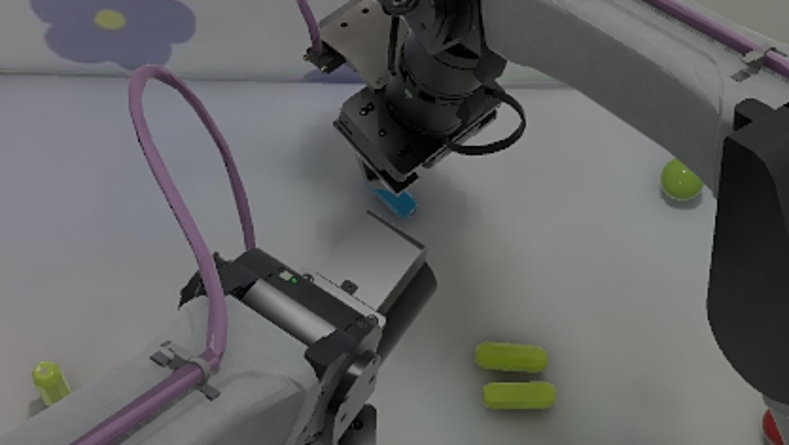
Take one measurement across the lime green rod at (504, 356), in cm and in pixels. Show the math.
True size ≈ 5.3 cm
Endpoints: (475, 354), (546, 360)
Size in the image = sqrt((546 - 475)^2 + (360 - 354)^2) = 71 px
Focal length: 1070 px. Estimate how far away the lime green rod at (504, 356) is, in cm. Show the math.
Distance from the camera = focal length * true size / size in the image = 1070 * 5.3 / 71 = 79.9 cm
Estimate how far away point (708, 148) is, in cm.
44.8
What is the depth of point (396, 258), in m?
0.531
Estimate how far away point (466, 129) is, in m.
0.727
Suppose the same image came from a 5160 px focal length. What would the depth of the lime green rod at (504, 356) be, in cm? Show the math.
Distance from the camera = focal length * true size / size in the image = 5160 * 5.3 / 71 = 385.2 cm
